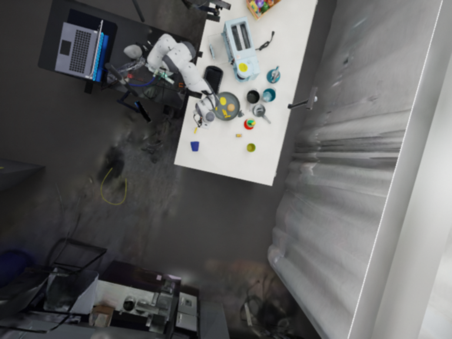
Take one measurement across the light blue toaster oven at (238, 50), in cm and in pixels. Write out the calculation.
Real size ≈ 36.2 cm
Edge pixels: (212, 57), (254, 46)
Apparent size = √((254 − 212)² + (57 − 46)²) = 43 px
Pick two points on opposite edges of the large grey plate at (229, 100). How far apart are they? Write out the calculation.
Real size ≈ 25.2 cm
Edge pixels: (222, 120), (230, 93)
Apparent size = √((230 − 222)² + (120 − 93)²) = 28 px
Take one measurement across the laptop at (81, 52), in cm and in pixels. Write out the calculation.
Real size ≈ 38.3 cm
Edge pixels: (77, 76), (86, 28)
Apparent size = √((86 − 77)² + (76 − 28)²) = 49 px
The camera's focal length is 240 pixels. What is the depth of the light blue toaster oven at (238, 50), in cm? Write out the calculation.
Depth = focal length × real size ÷ apparent size = 240 × 36.2 ÷ 43 = 202.0 cm
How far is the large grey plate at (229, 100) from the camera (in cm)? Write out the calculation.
Depth = focal length × real size ÷ apparent size = 240 × 25.2 ÷ 28 = 216.0 cm
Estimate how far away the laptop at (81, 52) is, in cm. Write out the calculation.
Depth = focal length × real size ÷ apparent size = 240 × 38.3 ÷ 49 = 187.6 cm
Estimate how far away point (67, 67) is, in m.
1.901
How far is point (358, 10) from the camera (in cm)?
233.9
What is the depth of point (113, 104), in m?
2.716
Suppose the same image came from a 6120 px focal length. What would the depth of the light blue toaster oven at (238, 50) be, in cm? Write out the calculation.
Depth = focal length × real size ÷ apparent size = 6120 × 36.2 ÷ 43 = 5152.2 cm
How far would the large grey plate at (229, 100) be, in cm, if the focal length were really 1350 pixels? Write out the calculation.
Depth = focal length × real size ÷ apparent size = 1350 × 25.2 ÷ 28 = 1215.0 cm
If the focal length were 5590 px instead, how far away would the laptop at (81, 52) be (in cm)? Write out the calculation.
Depth = focal length × real size ÷ apparent size = 5590 × 38.3 ÷ 49 = 4369.3 cm
